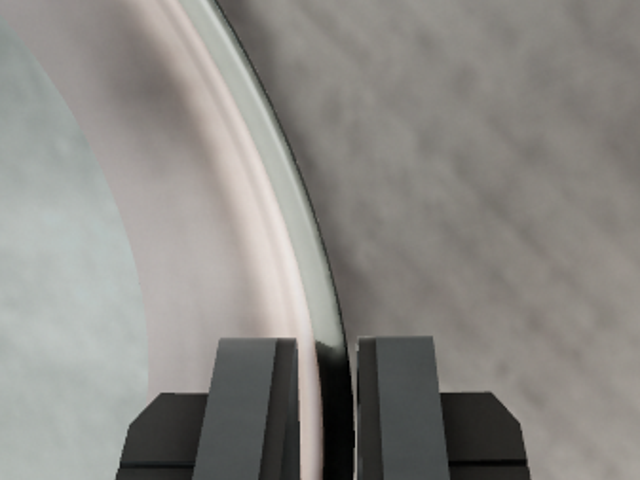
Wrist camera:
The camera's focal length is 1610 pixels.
**Are the camera and the spot at [109, 154] more than 80 millimetres apart? (yes/no)**
yes

**From the viewpoint of this shot, is the spot at [473, 446] under 63 millimetres away? (yes/no)**
no

**how much further is the spot at [52, 249] than the spot at [185, 4] from the cam
Use a full sentence.**
The distance from the camera to the spot at [52, 249] exceeds that to the spot at [185, 4] by 31 millimetres.

**How far is the spot at [314, 380] from the spot at [52, 249]? Use a full sentence.**
The direct distance between the spot at [314, 380] and the spot at [52, 249] works out to 35 millimetres.

**Which has the lower depth value, the spot at [122, 258] or the spot at [240, 475]? Use a full sentence.**
Comparing the spot at [122, 258] with the spot at [240, 475], the nearer to the camera is the spot at [240, 475].

